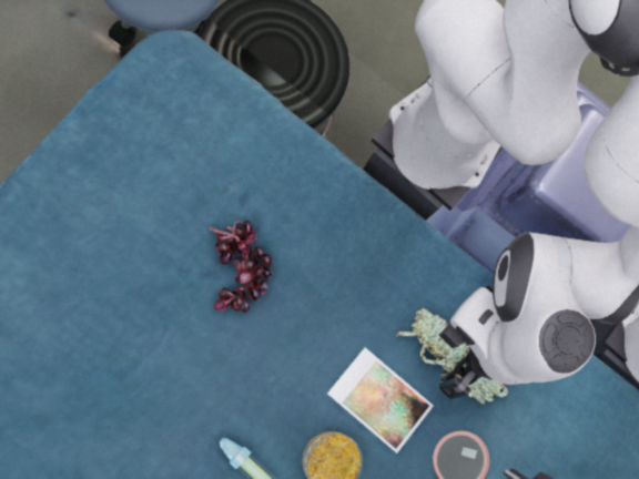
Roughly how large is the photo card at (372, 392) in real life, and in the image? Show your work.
True size ≈ 13.8 cm
Endpoints: (346, 370), (414, 429)
Size in the image = √((414 − 346)² + (429 − 370)²) = 90 px
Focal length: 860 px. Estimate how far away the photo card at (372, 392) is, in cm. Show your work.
Depth = focal length × true size ÷ size in the image = 860 × 13.8 ÷ 90 = 131.9 cm
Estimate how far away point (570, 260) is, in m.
1.016
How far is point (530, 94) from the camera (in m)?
0.986
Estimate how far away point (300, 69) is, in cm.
169.4
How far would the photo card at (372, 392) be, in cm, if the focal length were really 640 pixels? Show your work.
Depth = focal length × true size ÷ size in the image = 640 × 13.8 ÷ 90 = 98.1 cm
